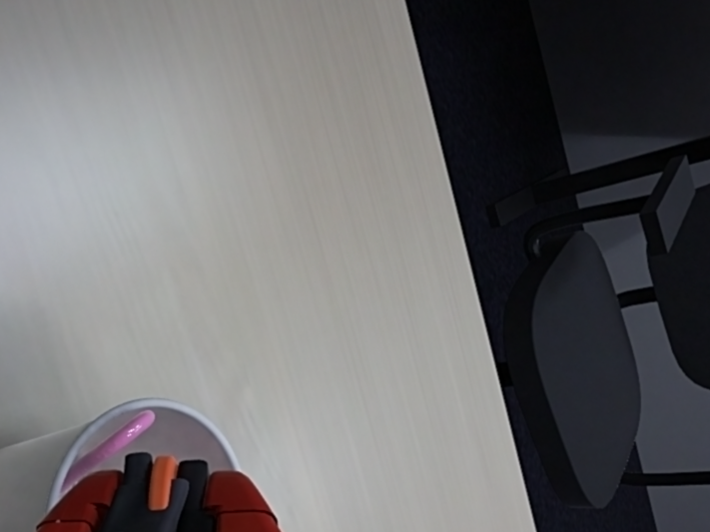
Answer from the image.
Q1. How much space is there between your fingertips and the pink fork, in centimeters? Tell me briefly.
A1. It's 8.6 centimeters.

